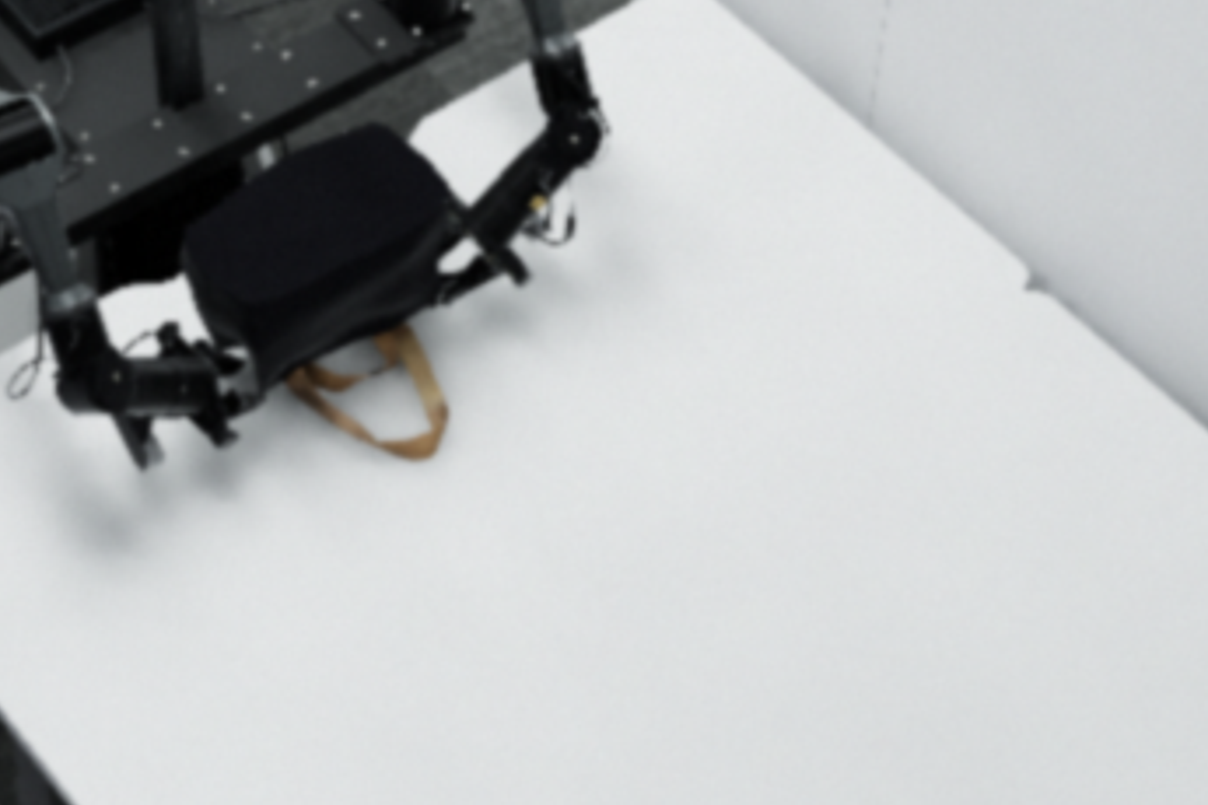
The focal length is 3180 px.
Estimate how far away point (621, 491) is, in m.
3.257
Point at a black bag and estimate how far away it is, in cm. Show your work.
Pixel: (309, 278)
Opposite edges: (279, 161), (427, 458)
Apparent span = √((427 - 279)² + (458 - 161)²) = 332 px
Physical span ≈ 34.3 cm
Distance = focal length · physical span / apparent span = 3180 · 34.3 / 332 = 328.5 cm
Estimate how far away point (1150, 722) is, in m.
3.068
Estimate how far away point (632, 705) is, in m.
3.088
